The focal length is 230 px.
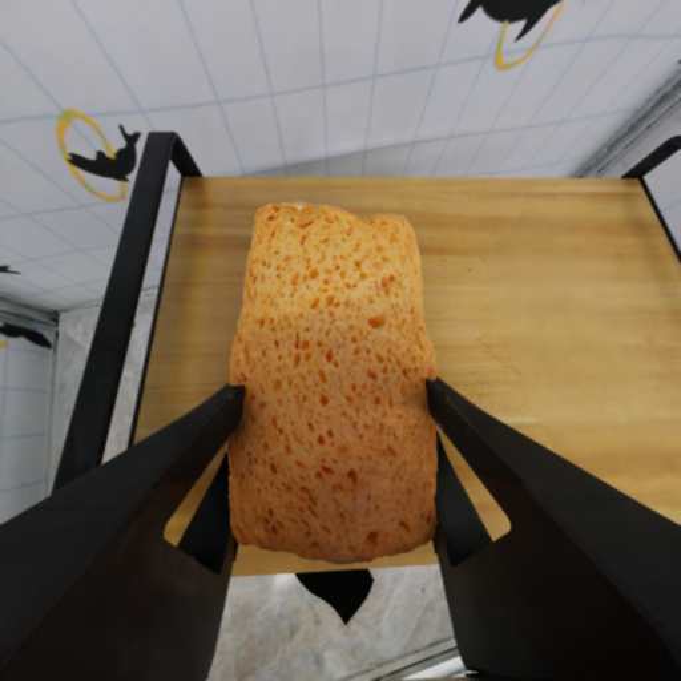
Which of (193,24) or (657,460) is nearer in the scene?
(657,460)

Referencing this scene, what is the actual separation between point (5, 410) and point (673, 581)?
0.74 meters

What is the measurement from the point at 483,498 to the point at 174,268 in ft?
0.60

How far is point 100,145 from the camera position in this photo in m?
0.27

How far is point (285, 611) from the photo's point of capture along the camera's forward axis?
357mm

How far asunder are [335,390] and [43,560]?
0.06 m

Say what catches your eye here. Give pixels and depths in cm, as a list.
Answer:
- orange cleaning sponge (351, 315): 7.7 cm

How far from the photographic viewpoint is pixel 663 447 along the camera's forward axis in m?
0.11

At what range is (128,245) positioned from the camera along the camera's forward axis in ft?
0.32

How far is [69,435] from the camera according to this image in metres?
0.08

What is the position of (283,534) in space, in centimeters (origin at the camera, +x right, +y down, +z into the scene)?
(-1.6, 5.4, 6.5)

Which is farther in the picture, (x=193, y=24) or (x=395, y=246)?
(x=193, y=24)

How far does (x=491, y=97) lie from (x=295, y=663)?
34.39 inches

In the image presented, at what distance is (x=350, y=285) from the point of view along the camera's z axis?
7.9 centimetres

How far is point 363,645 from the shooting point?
0.35 m

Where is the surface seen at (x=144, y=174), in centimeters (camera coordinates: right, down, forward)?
(-9.2, -7.7, 10.8)

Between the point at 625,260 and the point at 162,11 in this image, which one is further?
the point at 162,11

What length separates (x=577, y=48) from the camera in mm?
306
